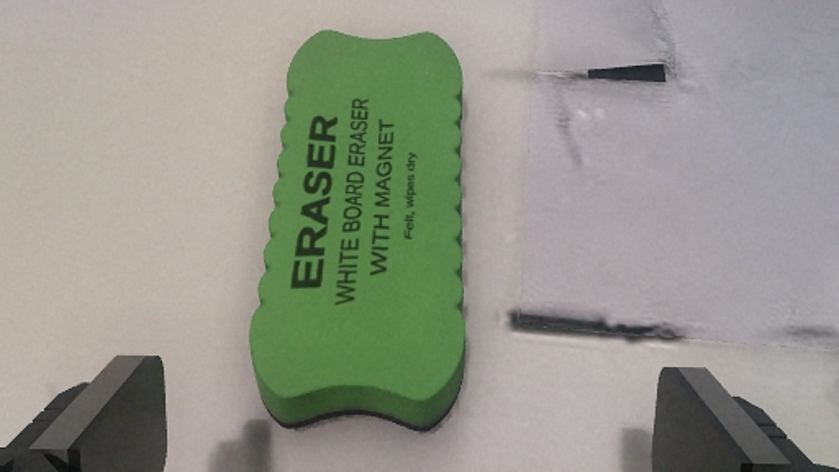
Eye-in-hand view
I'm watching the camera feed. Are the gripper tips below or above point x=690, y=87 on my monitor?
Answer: Below
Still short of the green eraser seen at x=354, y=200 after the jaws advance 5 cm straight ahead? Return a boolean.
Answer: True
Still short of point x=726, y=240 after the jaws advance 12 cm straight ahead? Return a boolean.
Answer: False
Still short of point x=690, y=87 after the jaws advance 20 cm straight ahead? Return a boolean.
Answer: False
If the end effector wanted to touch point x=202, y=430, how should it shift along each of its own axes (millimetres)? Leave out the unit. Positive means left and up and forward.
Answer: +53, -32, +53
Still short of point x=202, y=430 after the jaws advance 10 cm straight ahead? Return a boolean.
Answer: False
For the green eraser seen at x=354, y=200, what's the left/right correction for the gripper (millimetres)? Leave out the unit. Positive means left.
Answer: +16
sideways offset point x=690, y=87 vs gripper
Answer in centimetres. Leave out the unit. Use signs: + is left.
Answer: -9.2
